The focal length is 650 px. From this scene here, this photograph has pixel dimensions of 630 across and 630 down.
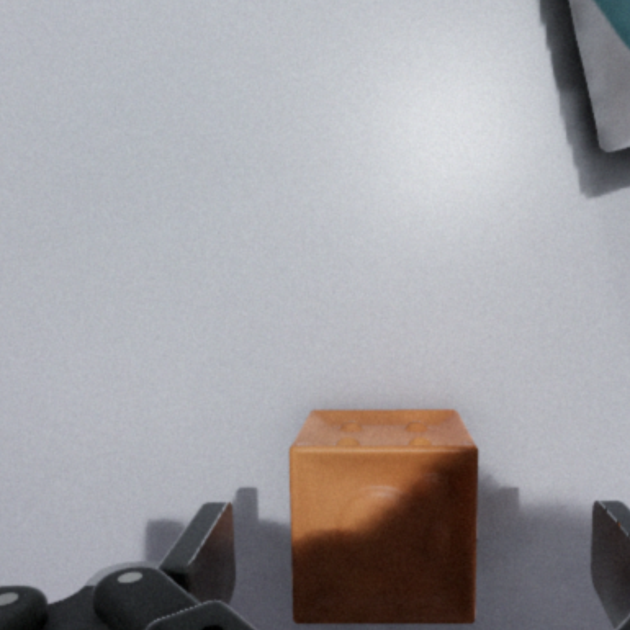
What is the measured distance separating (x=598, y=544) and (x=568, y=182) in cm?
13.0

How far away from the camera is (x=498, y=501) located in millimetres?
230

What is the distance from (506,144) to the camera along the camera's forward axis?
22.3cm

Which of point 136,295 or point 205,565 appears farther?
point 136,295

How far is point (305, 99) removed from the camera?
0.754 feet

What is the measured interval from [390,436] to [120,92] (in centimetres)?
14.9

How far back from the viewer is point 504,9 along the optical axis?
221 mm

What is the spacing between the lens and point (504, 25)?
0.725 ft

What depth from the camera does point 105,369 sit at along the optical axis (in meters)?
0.243

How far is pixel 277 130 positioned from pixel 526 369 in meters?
0.121

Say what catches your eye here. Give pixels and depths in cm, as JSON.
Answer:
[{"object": "small orange cube", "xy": [352, 524], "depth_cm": 18.3}]

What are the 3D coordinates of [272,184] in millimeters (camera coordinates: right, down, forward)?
(-14, -45, 233)

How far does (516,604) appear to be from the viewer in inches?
9.09

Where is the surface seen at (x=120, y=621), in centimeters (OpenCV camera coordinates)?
(-2.9, 4.6, 9.8)

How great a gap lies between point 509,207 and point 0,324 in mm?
186

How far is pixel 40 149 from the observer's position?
0.241 metres
